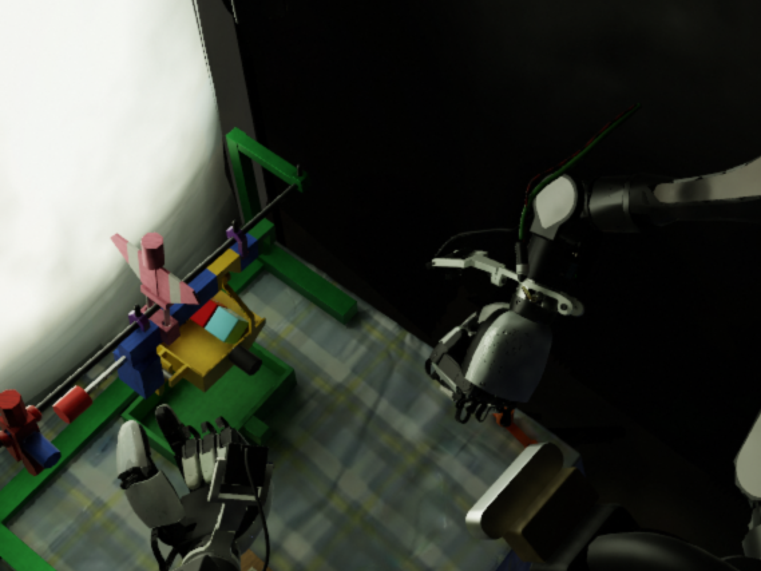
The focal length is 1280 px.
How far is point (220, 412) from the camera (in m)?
1.46
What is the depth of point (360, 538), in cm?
138.8
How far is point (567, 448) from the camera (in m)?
1.46
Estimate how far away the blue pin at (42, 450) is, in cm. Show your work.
Physical size ≈ 3.4 cm
Opposite edges: (27, 437), (56, 463)
Size in pixels = √((56 - 27)² + (463 - 437)²) = 39 px
Depth = focal length × physical size / size in pixels = 1280 × 3.4 / 39 = 111.6 cm
